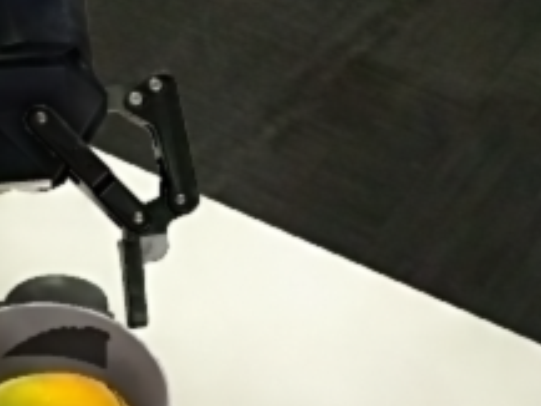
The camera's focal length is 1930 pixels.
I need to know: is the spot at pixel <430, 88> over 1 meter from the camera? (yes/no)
yes
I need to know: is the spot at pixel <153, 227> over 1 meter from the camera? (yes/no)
no
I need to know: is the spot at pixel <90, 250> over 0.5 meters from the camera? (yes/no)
yes
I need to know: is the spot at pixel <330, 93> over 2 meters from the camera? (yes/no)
yes
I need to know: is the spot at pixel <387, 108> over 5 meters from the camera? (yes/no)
no
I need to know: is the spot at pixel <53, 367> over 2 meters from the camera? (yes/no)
no
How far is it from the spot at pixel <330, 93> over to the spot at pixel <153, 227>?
1.9 meters
